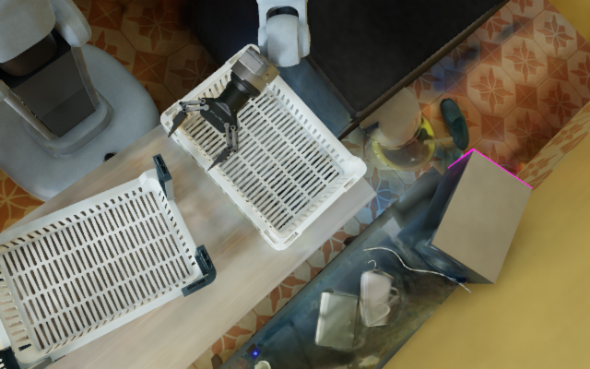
<question>Need the closer of the dark slotted post located at (160, 170) and the white power adapter located at (383, 291) to the camera. Answer in a sentence.</question>
<answer>From the camera's viewpoint, the closer of the dark slotted post located at (160, 170) and the white power adapter located at (383, 291) is the dark slotted post.</answer>
<question>How far would I have to move to get from the white power adapter located at (383, 291) to the dark slotted post located at (160, 170) in a straight line? Use mm. Answer in a sentence.</question>
<answer>Going straight from the white power adapter located at (383, 291) to the dark slotted post located at (160, 170) covers 937 mm.</answer>
<question>How wide should I open the fingers to get around the white power adapter located at (383, 291)? Use mm. Answer in a sentence.</question>
<answer>Width-wise, the white power adapter located at (383, 291) comes in at 138 mm.</answer>
<question>Depth of the white basket located at (28, 359) from the viewer? Use mm. Answer in a sentence.</question>
<answer>The range from the camera to the white basket located at (28, 359) is 868 mm.</answer>
